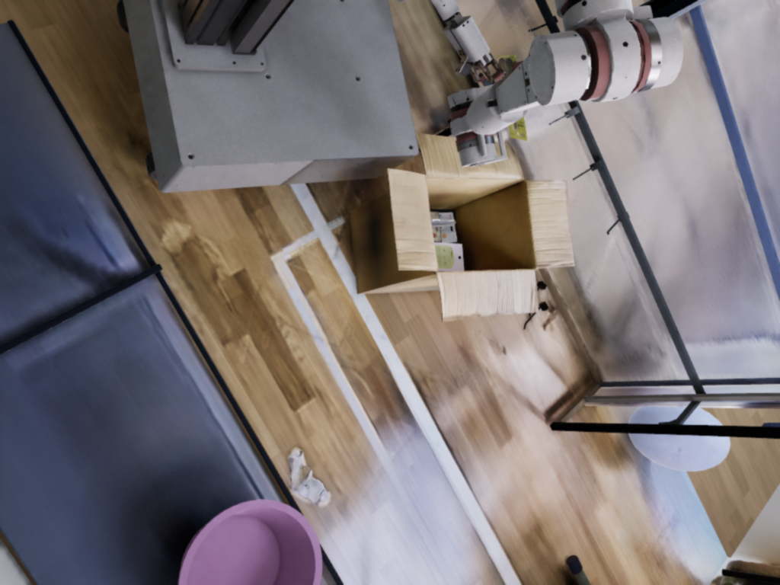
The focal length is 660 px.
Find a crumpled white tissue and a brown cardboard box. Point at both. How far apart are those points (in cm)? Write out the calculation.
Crumpled white tissue: pixel (310, 488), depth ≈ 172.9 cm
Brown cardboard box: pixel (537, 234), depth ≈ 173.8 cm
Offset across the image ≈ 88.8 cm
Depth offset = 173.8 − 172.9 = 0.9 cm
Distance = √(offset across the image² + depth offset²) = √(88.8² + 0.9²) = 88.8 cm
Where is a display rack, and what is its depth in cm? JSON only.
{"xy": [654, 396], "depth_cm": 204.3}
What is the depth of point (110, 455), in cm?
140.9
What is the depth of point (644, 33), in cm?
80.1
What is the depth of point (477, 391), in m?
2.071
